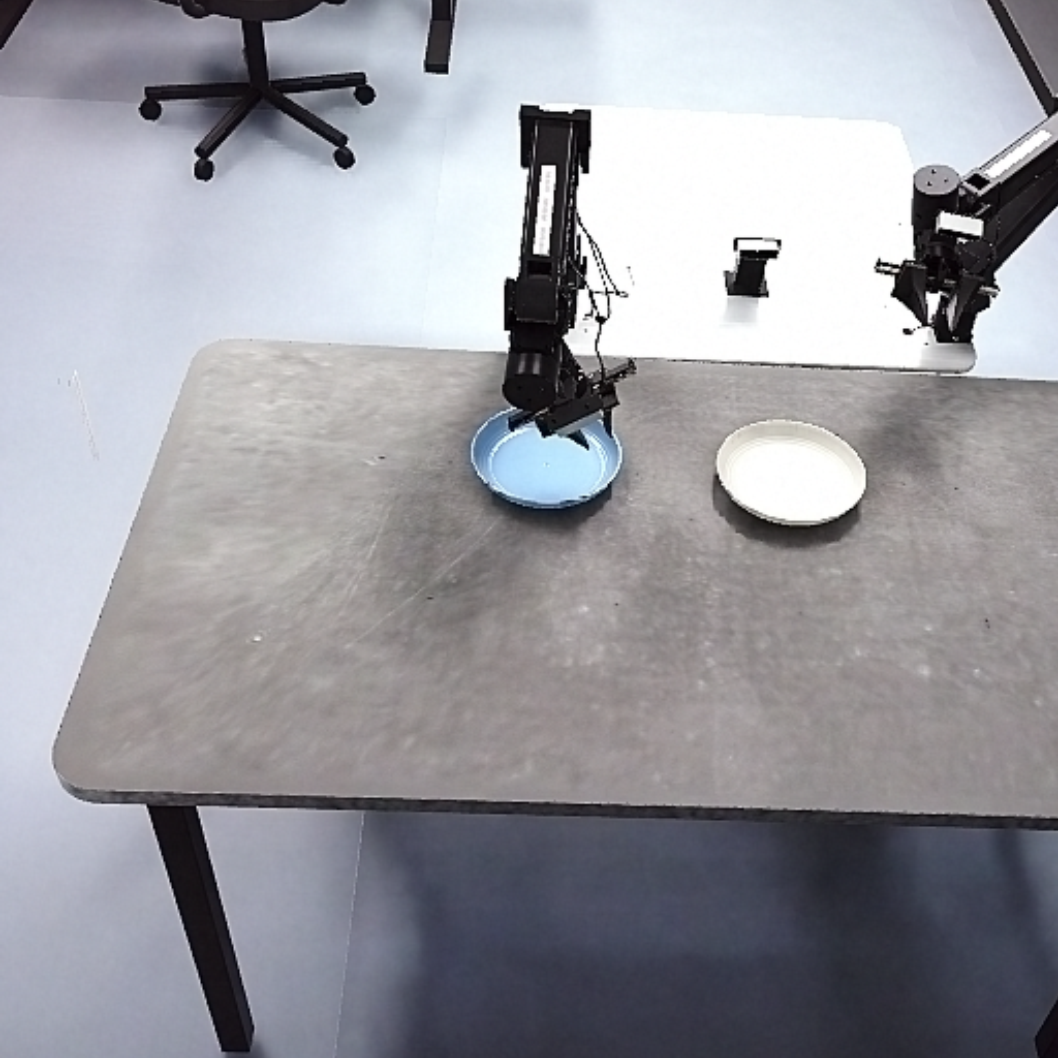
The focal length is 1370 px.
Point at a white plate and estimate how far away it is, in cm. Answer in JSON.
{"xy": [749, 463], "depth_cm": 184.3}
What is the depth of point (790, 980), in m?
2.13
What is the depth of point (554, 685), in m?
1.55
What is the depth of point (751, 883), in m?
2.24
